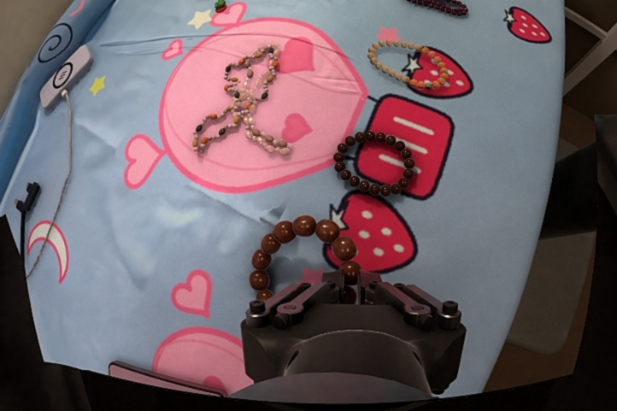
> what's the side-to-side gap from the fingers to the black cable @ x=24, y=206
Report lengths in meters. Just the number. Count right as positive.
-0.420
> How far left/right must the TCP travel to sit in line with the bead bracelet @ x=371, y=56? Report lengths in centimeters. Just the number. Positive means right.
2.2
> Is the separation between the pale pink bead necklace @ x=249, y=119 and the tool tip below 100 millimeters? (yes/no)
no
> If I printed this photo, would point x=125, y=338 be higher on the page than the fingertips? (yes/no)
no
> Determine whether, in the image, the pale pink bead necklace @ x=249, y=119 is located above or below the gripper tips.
above
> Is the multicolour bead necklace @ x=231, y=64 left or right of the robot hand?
left
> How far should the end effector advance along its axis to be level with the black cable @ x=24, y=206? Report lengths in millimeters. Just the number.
46
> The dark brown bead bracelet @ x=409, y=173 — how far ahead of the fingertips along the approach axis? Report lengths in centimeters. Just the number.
4.8
